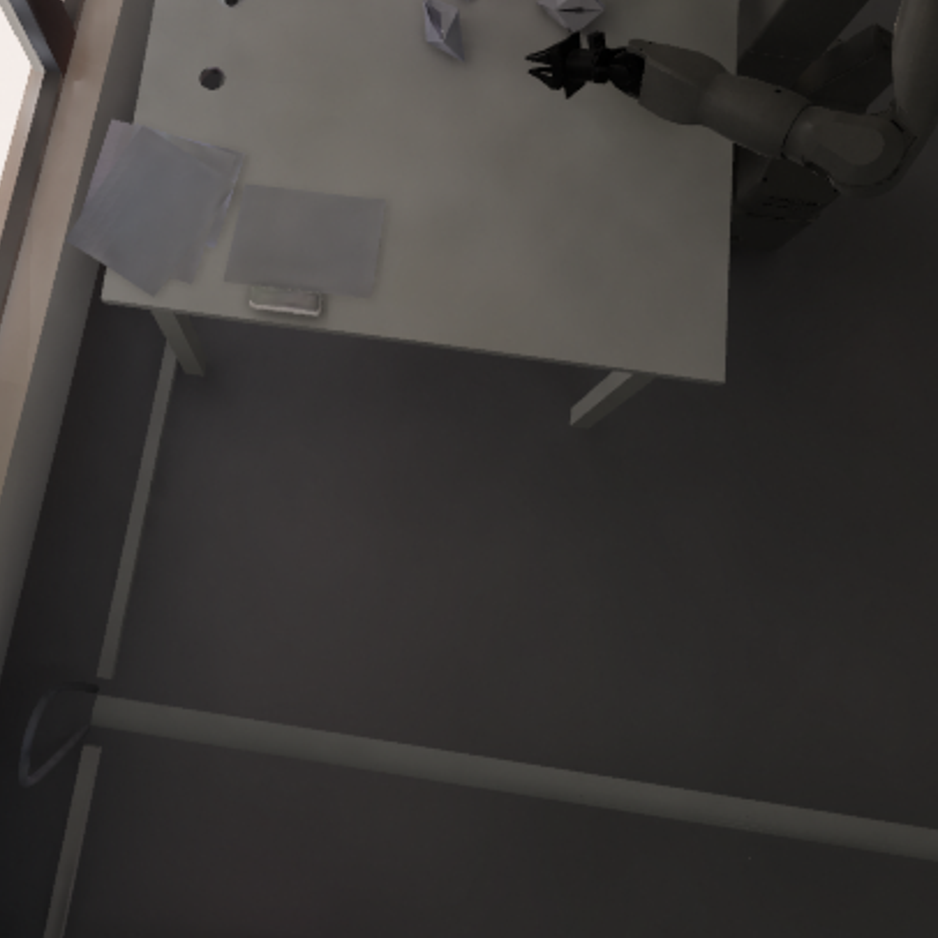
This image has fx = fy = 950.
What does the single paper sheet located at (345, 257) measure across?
Looks like 0.29 m.
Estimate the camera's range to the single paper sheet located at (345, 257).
It's 1.87 m away.
